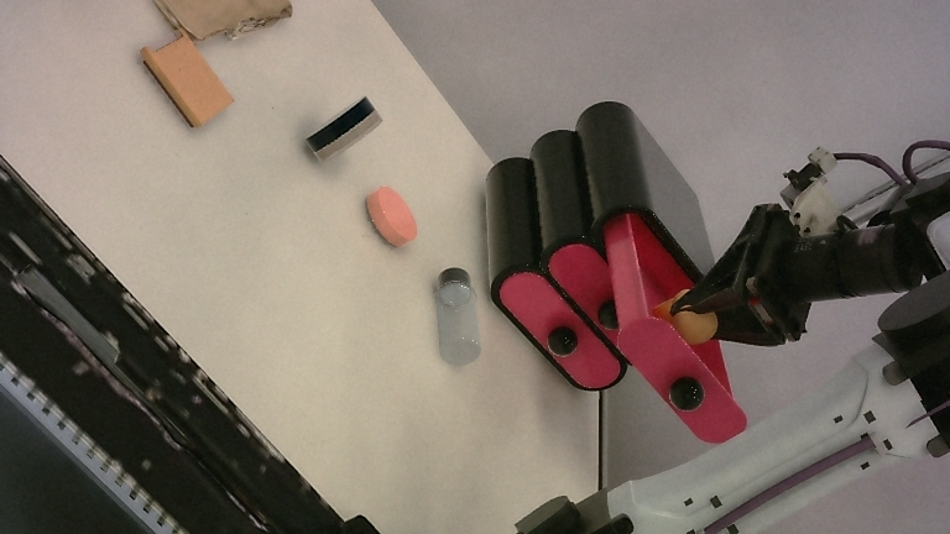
Comparing the drawer box and the round jar at pixel (322,156), the smaller distance from the camera belongs to the round jar.
From the image, the width of the translucent bottle at pixel (465,343) is estimated at 1.4 inches.
The z-distance from the camera to the translucent bottle at pixel (465,343) is 41.9 inches.
Measured along its longest side, the translucent bottle at pixel (465,343) is about 2.8 inches.
